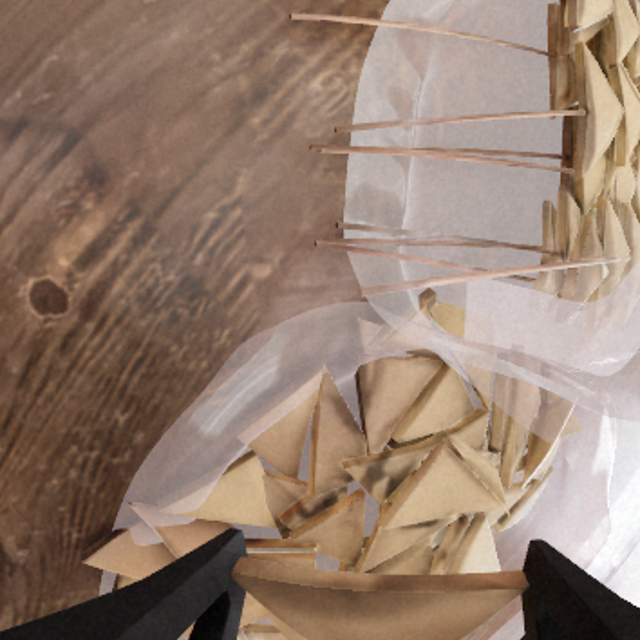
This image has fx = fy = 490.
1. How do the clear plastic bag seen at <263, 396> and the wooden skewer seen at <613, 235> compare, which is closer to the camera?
the clear plastic bag
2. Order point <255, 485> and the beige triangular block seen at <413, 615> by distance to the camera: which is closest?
the beige triangular block seen at <413, 615>
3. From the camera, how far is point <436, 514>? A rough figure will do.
20 centimeters
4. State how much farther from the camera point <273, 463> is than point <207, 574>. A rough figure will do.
13 centimeters
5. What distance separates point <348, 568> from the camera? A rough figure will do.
24 centimeters
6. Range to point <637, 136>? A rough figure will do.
22 centimeters
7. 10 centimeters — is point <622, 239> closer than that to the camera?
no
